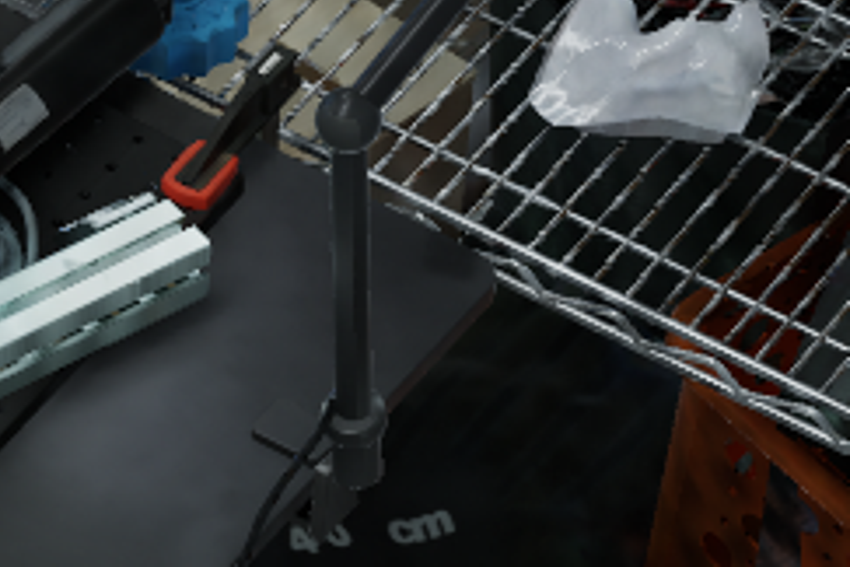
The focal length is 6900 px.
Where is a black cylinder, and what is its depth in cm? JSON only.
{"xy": [68, 47], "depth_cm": 369.4}
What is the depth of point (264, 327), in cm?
362.5
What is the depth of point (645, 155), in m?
4.010
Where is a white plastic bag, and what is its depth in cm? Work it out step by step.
Position in the image: (592, 85)
Edges: (542, 58), (762, 74)
Apparent size = sqrt((762 - 542)^2 + (74 - 58)^2) = 221 px
Real size: about 12.0 cm
Depth = focal length * real size / apparent size = 6900 * 12.0 / 221 = 374.7 cm
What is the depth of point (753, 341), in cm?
406.8
